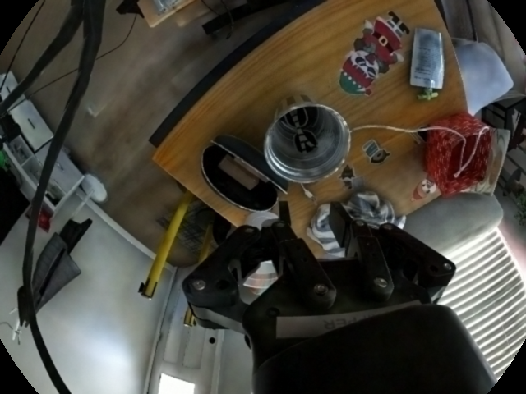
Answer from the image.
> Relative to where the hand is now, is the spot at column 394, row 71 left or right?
right
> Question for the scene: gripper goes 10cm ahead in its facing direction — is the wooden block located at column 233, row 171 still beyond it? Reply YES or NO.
YES
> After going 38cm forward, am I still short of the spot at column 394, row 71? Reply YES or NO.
NO
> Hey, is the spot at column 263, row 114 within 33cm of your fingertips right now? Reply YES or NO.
YES
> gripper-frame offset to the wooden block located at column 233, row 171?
left by 9.6cm, down by 1.7cm, forward by 19.1cm
